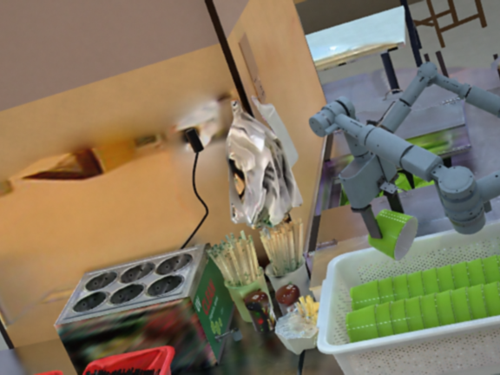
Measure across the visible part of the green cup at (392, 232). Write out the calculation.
Physical size: about 10.0 cm
Endpoints: (384, 254), (400, 213)
Apparent size = sqrt((400 - 384)^2 + (254 - 213)^2) = 44 px
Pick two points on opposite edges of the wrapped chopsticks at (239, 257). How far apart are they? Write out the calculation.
Physical size: about 10.7 cm
Endpoints: (221, 271), (254, 248)
Apparent size = sqrt((254 - 221)^2 + (271 - 248)^2) = 40 px
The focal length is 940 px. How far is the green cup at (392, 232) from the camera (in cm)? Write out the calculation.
Depth = focal length * physical size / apparent size = 940 * 10.0 / 44 = 213.6 cm
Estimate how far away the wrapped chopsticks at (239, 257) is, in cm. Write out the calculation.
Depth = focal length * physical size / apparent size = 940 * 10.7 / 40 = 251.4 cm
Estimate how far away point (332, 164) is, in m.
3.177
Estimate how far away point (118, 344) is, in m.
2.463
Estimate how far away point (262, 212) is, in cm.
246.2
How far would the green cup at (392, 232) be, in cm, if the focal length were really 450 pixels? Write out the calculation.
Depth = focal length * physical size / apparent size = 450 * 10.0 / 44 = 102.3 cm
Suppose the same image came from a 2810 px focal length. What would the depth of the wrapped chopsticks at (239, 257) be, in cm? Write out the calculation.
Depth = focal length * physical size / apparent size = 2810 * 10.7 / 40 = 751.7 cm
